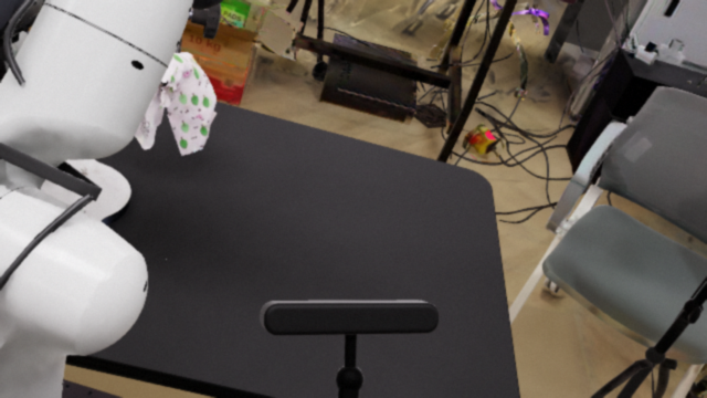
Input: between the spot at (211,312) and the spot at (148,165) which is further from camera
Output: spot at (148,165)
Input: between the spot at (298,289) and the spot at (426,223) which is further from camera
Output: spot at (426,223)
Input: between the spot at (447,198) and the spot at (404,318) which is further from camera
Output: spot at (447,198)
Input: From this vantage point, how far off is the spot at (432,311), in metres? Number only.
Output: 0.78
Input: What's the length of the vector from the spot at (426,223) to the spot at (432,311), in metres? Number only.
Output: 0.71
